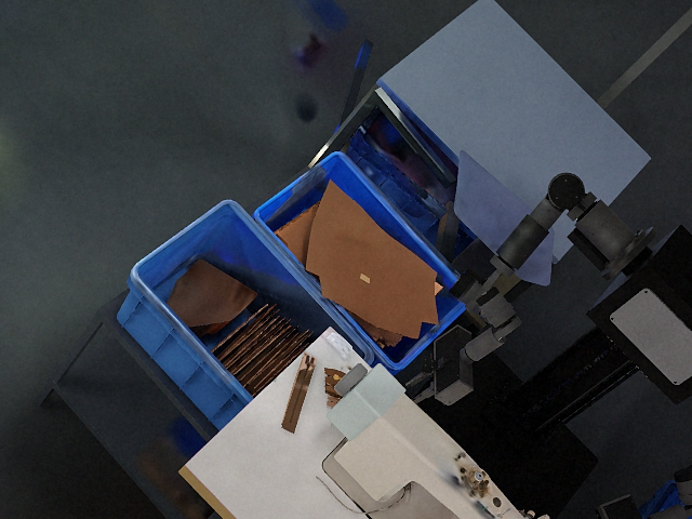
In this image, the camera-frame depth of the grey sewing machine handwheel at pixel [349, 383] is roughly 3.1 m.
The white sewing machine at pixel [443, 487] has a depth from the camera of 3.1 m.
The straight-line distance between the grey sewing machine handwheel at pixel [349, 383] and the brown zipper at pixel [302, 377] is 0.2 m.
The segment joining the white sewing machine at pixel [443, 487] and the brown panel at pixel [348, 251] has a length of 0.8 m.
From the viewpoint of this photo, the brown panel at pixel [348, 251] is 3.6 m away.
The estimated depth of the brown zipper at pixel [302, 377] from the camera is 3.3 m.
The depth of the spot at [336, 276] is 3.6 m.
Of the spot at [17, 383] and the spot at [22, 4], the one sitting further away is the spot at [22, 4].
